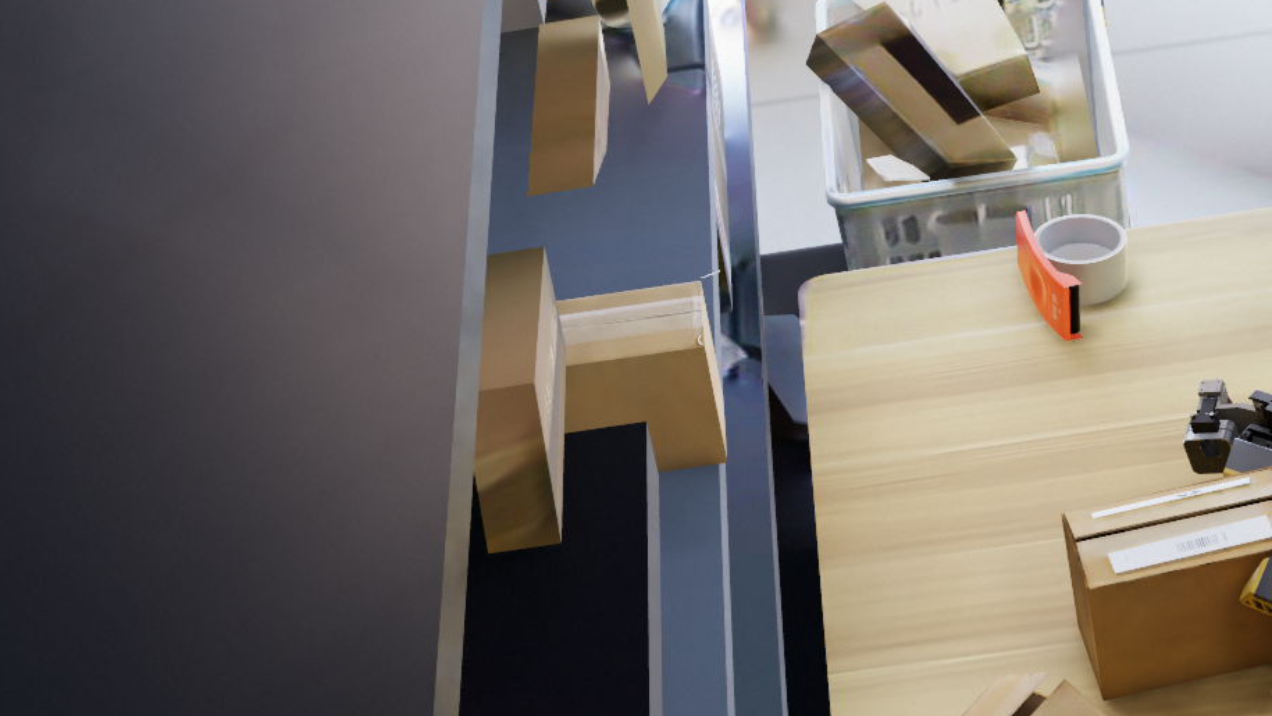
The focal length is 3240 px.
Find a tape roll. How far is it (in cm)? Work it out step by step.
Location: (1094, 255)
Edge pixels: (1020, 271), (1127, 271)
Apparent size = 1127 − 1020 = 107 px
Actual size ≈ 10.1 cm
Distance from the camera = focal length × actual size / apparent size = 3240 × 10.1 / 107 = 305.8 cm
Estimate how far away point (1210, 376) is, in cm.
290.2
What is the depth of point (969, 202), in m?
3.529
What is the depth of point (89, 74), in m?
1.790
